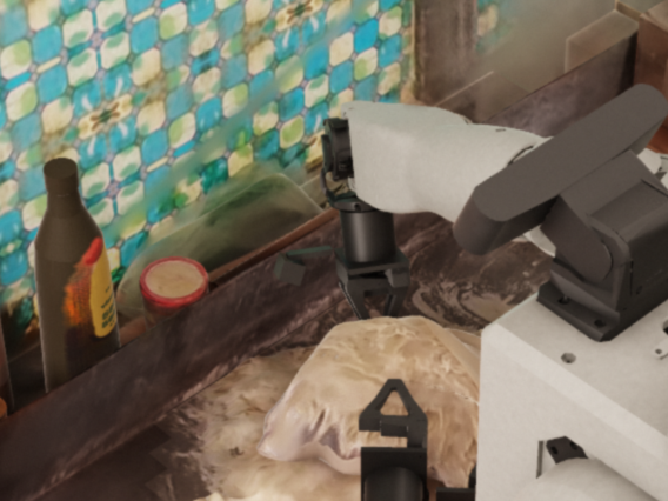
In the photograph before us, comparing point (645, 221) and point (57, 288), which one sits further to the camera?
point (57, 288)

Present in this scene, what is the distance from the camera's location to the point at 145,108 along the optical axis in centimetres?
242.5

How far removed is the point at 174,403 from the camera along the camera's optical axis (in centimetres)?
243.3

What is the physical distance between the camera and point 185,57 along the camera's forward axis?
2430 mm

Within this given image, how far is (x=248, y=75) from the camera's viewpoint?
2.52 metres

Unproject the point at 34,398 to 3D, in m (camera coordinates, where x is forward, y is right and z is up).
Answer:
(2.422, -0.323, -0.159)

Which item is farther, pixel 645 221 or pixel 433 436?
pixel 433 436

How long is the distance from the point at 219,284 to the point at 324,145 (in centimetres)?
19.3

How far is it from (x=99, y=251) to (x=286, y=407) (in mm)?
259

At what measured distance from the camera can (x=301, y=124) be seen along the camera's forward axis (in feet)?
8.63

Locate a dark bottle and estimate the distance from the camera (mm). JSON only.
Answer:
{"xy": [62, 245], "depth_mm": 2212}

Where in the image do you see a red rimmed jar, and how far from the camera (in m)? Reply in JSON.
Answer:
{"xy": [181, 275], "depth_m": 2.397}

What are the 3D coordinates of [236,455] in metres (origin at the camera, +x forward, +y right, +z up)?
(2.369, -0.102, -0.217)

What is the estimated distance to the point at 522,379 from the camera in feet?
4.80

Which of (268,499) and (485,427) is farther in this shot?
(268,499)

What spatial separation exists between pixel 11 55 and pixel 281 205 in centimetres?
44.1

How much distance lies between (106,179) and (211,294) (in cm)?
17.8

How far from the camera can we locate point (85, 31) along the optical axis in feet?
7.56

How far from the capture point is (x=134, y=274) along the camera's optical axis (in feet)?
8.24
